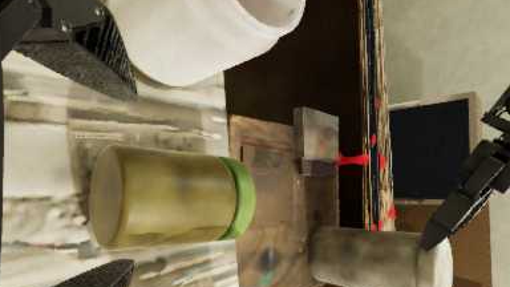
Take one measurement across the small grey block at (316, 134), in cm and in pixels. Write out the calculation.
Actual size ≈ 11.2 cm
Edges: (316, 110), (316, 175)
Size in pixels = 175 - 110 = 65 px
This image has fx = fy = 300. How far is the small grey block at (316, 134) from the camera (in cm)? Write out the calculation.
Depth = focal length × actual size / size in pixels = 300 × 11.2 / 65 = 51.7 cm
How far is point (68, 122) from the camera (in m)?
0.244
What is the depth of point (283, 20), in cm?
22.7
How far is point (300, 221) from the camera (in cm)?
52.0
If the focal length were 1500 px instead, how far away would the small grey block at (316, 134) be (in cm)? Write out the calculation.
Depth = focal length × actual size / size in pixels = 1500 × 11.2 / 65 = 258.5 cm
